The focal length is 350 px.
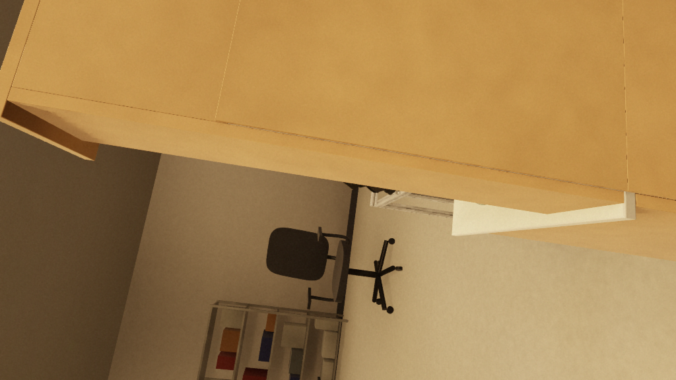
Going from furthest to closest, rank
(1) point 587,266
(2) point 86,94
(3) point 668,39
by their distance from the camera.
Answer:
1. (1) point 587,266
2. (3) point 668,39
3. (2) point 86,94

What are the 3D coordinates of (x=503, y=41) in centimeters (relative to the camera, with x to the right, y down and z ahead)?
(12.6, -11.3, 26.7)

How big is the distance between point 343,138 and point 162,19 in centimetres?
14.6

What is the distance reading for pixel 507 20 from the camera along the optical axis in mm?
271

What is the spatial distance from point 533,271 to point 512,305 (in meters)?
0.184

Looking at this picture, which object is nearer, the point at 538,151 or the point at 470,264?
the point at 538,151

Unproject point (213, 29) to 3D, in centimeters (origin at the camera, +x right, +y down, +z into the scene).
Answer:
(-8.5, -11.0, 23.9)

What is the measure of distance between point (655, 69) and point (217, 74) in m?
0.341

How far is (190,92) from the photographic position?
230mm

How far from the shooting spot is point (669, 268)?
854 millimetres

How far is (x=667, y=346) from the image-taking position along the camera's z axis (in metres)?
0.832

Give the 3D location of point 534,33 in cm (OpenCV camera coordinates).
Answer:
(15.3, -12.2, 27.2)

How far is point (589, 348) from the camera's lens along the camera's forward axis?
1039mm

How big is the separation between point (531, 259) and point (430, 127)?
1.326 m

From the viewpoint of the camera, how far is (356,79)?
244 millimetres

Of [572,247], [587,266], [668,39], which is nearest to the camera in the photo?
[668,39]

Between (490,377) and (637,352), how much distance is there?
0.705 m

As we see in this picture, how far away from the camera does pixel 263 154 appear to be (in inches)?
10.15

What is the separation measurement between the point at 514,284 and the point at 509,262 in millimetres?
97

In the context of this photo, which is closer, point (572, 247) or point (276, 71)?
point (276, 71)

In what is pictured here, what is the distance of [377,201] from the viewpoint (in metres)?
1.176

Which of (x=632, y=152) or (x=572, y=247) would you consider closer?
(x=632, y=152)

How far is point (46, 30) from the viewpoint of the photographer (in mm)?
224
